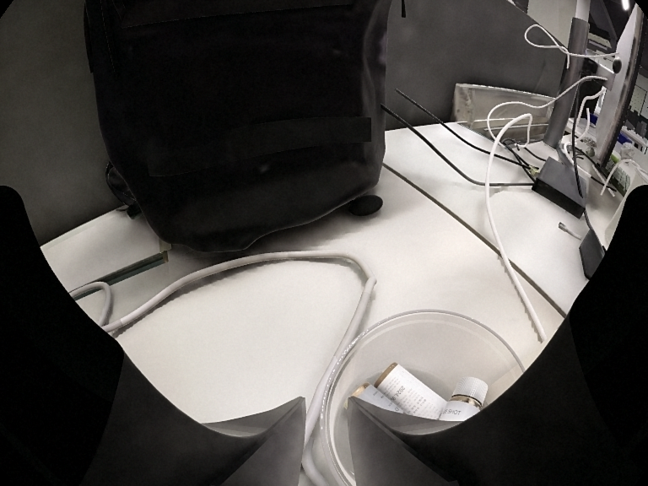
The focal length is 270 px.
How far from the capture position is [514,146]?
2.701 ft

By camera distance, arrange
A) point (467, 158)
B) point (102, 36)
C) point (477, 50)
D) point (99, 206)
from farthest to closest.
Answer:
1. point (477, 50)
2. point (467, 158)
3. point (99, 206)
4. point (102, 36)

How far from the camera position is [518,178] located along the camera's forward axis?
41.2cm

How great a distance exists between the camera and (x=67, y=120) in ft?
0.75

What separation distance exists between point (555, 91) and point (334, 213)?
1477 mm

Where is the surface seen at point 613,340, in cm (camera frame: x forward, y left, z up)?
(1.4, -2.8, -1.0)

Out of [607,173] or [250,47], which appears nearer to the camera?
[250,47]

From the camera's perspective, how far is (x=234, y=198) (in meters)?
0.24

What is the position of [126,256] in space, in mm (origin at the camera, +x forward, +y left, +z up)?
(268, 238, -17)

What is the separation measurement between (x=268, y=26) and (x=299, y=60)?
47 millimetres

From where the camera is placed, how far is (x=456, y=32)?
443 mm

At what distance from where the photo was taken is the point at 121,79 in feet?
0.60

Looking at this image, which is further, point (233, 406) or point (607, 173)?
point (607, 173)

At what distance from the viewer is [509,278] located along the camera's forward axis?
247 millimetres

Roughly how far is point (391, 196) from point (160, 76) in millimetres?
304

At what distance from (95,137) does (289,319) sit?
37.1 cm

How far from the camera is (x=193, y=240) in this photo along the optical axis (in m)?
0.25
